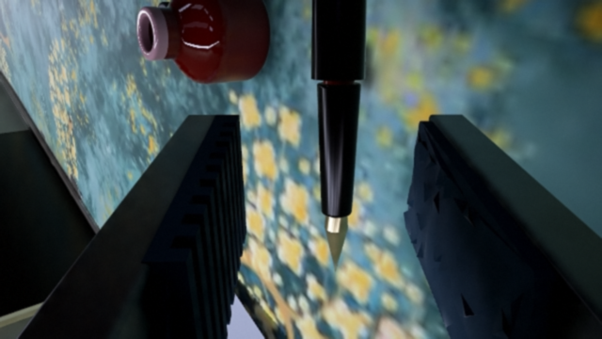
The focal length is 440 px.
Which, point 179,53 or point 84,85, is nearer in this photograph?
point 179,53

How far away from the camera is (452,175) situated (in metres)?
0.059

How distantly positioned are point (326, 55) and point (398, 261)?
10.5 centimetres

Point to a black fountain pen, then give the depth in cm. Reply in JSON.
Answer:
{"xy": [342, 138], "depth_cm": 9.3}

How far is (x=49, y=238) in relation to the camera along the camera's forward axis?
0.552 m

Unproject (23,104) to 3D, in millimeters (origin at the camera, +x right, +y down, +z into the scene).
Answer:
(-522, -123, 821)

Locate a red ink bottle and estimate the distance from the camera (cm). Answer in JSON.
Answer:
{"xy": [181, 36], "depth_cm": 18.4}

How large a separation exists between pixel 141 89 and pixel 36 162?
0.485 meters

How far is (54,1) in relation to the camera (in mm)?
491

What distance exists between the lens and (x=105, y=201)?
0.494 meters

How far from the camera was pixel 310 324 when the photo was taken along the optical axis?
0.226 meters

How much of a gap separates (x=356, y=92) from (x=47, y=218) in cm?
61.4

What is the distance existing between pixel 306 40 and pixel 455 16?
6.9 cm

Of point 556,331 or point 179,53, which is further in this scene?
point 179,53

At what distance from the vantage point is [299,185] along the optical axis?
208mm

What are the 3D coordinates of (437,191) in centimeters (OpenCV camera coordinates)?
(2.1, 0.3, 6.5)

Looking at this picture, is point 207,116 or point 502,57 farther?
point 502,57

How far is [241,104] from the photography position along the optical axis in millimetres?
233

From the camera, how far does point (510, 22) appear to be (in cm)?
11.9

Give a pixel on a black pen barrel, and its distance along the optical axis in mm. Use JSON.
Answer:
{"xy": [348, 40], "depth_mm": 86}
